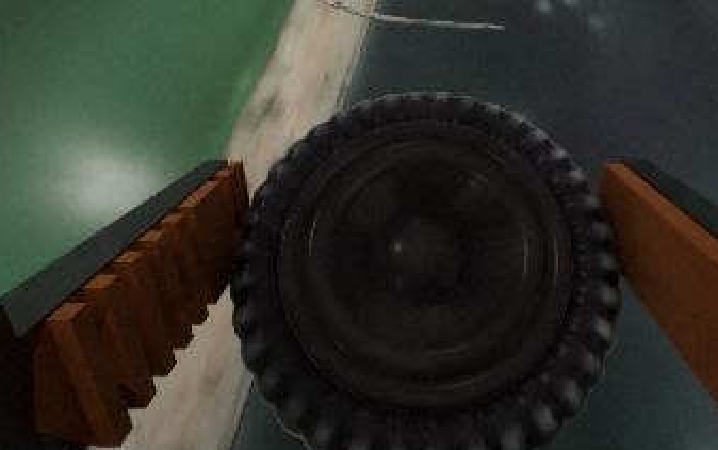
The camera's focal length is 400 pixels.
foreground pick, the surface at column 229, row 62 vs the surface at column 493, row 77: the surface at column 493, row 77
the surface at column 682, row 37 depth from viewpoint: 6.8 inches
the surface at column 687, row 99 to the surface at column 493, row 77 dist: 3.7 inches
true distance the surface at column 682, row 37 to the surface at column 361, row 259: 8.9 inches
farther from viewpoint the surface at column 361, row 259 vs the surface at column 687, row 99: the surface at column 687, row 99
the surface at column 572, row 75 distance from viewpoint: 6.9 inches
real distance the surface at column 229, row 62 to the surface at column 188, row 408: 7.0 inches
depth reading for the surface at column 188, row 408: 6.2 inches
